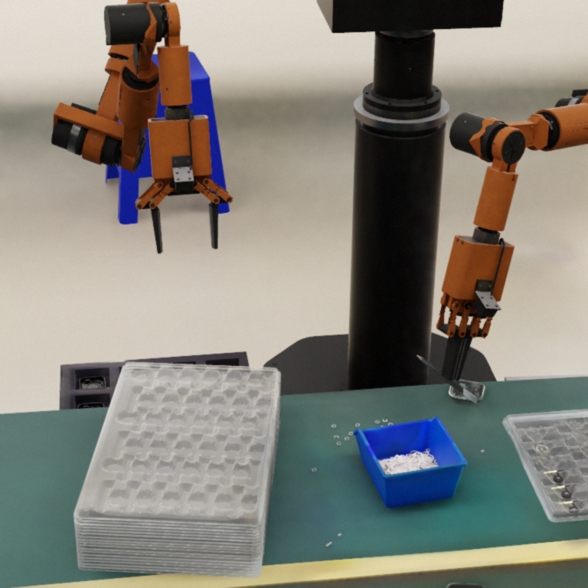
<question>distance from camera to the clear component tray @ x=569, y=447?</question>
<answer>1.73 metres</answer>
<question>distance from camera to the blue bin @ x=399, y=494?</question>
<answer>1.63 metres</answer>
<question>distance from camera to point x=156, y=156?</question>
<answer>1.75 metres</answer>
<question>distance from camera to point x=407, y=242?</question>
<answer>2.19 metres</answer>
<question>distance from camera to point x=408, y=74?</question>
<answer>2.07 metres</answer>
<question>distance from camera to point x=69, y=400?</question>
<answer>2.22 metres</answer>
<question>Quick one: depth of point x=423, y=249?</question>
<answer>2.22 metres</answer>
